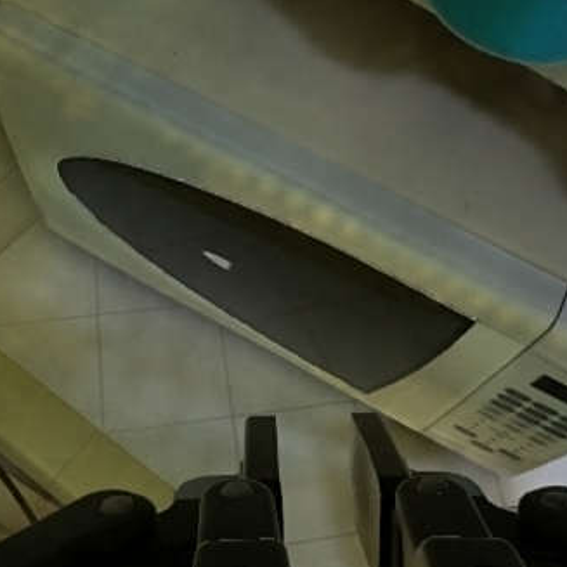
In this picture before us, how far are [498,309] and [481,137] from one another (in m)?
0.107

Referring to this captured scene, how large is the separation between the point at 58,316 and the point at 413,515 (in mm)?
538

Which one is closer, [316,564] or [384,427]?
[384,427]

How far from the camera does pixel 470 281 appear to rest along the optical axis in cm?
35.4

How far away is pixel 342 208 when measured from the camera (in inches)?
14.27

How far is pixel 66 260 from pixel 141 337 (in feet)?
0.344

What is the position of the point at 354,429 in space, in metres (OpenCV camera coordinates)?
(0.015, 0.031, 0.143)

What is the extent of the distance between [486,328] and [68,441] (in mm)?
352

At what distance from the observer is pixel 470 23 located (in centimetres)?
26.5

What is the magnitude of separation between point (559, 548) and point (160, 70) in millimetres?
354

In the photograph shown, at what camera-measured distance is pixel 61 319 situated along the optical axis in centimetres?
58.8

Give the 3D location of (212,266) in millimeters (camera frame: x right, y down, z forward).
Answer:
(-52, -12, 482)

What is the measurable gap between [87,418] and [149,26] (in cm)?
32.0

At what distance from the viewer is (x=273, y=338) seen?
0.543m

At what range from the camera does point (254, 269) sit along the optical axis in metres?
0.453

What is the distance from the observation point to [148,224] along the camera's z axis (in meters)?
0.479

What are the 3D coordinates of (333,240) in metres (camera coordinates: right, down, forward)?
(0.028, -0.025, 0.380)

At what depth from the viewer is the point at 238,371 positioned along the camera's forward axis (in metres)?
0.586

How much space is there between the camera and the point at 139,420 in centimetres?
55.7
